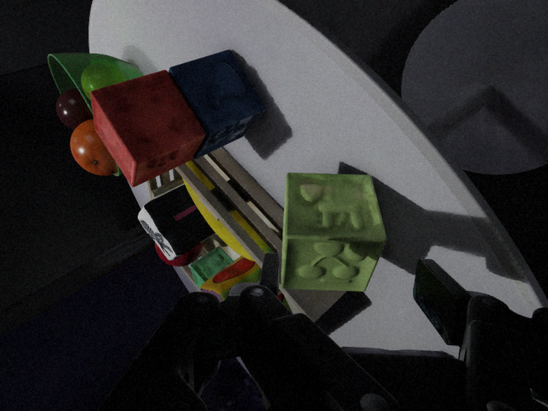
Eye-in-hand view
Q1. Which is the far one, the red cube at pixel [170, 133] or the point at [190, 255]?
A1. The more distant is the point at [190, 255].

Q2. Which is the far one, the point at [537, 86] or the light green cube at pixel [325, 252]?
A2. The more distant is the point at [537, 86].

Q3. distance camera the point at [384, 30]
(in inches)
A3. Estimated at 48.3 in.

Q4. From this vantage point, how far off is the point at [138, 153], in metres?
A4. The camera is 0.206 m from the point at [138, 153].

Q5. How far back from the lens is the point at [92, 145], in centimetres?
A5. The depth is 38.3 cm.

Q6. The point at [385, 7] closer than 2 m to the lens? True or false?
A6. true

